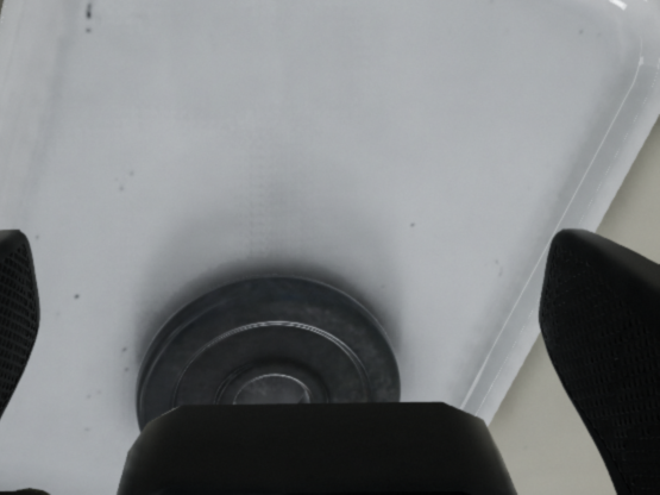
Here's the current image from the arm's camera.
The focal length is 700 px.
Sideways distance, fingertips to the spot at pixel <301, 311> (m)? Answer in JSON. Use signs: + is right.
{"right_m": 0.005}
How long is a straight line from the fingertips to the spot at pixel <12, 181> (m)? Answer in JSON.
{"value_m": 0.118}
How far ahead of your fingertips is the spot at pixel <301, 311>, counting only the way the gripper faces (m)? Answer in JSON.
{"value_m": 0.076}
